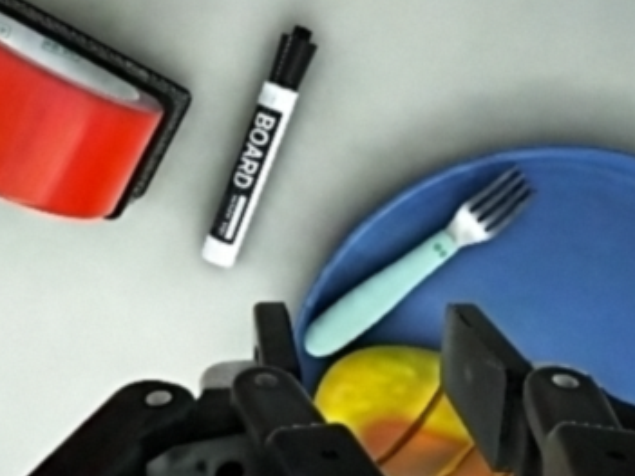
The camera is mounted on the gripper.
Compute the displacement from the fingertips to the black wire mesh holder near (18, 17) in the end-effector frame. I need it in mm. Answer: 116 millimeters left, 74 millimeters up, 141 millimeters forward.
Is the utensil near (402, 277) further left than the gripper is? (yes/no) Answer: No.
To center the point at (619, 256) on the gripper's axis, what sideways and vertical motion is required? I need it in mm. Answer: 161 millimeters right, 38 millimeters down.
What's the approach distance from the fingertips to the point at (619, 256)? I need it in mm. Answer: About 175 millimeters.
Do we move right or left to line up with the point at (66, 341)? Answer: Left.
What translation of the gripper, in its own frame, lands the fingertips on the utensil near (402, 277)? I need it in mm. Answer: 54 millimeters right, 49 millimeters down, 172 millimeters forward.
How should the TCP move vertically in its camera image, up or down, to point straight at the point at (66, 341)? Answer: Down.
